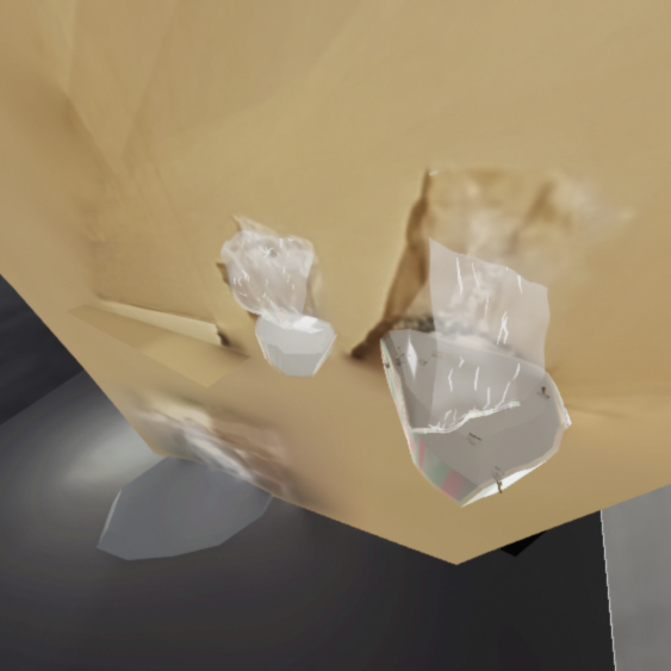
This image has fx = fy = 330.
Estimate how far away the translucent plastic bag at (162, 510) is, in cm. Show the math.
Real size: about 29.4 cm
Endpoints: (118, 495), (231, 536)
Size in pixels = sqrt((231 - 118)^2 + (536 - 495)^2) = 120 px
Depth = focal length * real size / size in pixels = 330 * 29.4 / 120 = 80.8 cm
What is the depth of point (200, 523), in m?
0.759
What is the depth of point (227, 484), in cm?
80.5
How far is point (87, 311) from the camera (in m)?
0.453
